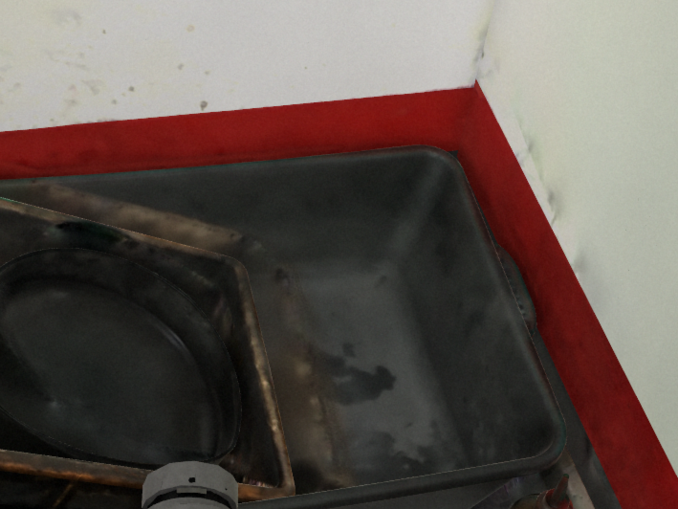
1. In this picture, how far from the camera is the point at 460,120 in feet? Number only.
4.6
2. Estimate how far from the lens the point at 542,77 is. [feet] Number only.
4.0
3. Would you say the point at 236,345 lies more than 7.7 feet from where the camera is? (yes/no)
No
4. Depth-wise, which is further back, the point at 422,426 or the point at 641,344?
point at 422,426
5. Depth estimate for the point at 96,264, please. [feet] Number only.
4.2
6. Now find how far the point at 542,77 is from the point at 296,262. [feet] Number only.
1.1
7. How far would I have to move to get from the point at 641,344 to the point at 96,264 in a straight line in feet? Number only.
1.6
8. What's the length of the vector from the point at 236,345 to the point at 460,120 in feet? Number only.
1.0
